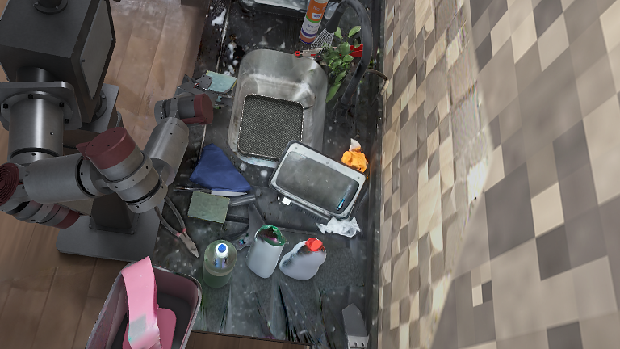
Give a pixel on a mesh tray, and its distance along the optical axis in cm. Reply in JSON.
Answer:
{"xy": [261, 119], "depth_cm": 186.4}

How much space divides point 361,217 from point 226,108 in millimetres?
551

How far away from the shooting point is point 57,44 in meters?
1.097

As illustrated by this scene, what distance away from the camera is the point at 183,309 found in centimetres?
123.0

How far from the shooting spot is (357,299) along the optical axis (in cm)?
145.3

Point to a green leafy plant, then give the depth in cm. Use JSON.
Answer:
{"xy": [343, 64], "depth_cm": 167.2}

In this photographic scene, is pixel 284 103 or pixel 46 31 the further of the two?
pixel 284 103

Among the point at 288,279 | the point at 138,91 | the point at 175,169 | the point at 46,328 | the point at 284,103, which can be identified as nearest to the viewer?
the point at 175,169

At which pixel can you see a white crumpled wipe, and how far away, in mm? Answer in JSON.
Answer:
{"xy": [343, 229], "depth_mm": 1522}

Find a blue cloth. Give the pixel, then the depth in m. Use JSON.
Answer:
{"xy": [218, 177], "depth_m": 1.506}

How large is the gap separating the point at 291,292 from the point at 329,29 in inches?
31.59

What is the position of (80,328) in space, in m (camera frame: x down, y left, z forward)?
(0.632, 0.944, 2.111)

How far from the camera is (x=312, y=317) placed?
140.4 centimetres

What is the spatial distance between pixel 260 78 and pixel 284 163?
1.642ft

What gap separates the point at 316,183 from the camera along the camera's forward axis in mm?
1552

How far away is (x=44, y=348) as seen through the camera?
6.735 feet

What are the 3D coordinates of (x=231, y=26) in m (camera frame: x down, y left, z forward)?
(-0.515, 0.274, 1.788)

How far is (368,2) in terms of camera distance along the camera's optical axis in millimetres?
1950

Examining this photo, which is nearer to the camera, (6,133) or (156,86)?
(6,133)

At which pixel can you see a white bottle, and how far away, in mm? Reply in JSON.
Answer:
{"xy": [308, 250], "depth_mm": 1241}

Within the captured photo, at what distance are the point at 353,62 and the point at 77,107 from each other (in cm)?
99.5

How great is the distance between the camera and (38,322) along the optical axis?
6.845 ft
